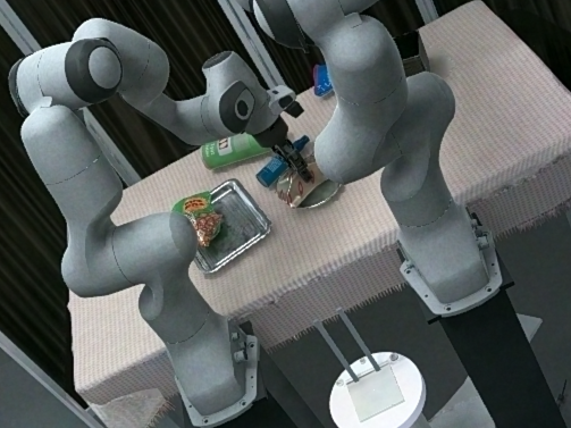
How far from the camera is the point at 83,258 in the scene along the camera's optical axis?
5.101ft

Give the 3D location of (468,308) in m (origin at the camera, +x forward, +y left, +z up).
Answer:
(1.626, -0.327, -0.169)

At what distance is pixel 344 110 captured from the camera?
1399mm

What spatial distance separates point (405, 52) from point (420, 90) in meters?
0.73

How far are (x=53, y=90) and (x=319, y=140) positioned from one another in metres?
0.44

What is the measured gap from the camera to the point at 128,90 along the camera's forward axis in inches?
63.73

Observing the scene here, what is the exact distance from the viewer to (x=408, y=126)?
148.6cm

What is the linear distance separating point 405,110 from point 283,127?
1.603 ft

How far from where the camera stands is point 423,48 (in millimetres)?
2161

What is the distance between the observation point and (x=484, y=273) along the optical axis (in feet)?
5.33

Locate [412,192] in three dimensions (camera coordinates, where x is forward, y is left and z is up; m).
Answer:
(1.567, -0.219, 0.037)

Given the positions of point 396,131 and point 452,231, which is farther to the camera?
point 452,231

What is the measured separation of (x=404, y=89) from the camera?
1377mm

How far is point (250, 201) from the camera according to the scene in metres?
2.10

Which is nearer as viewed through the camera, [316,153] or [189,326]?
[316,153]

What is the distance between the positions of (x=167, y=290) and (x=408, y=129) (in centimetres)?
50.1

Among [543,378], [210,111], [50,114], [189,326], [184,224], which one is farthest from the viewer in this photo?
[543,378]

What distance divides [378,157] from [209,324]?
1.549ft

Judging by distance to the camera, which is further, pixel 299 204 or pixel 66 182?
pixel 299 204

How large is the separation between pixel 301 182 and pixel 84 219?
0.61 m

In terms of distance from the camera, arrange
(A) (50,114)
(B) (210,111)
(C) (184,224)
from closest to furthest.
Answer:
(A) (50,114) < (C) (184,224) < (B) (210,111)

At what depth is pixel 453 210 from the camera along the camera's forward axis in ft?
5.36

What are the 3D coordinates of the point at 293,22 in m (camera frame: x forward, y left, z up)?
(1.248, -0.011, 0.263)
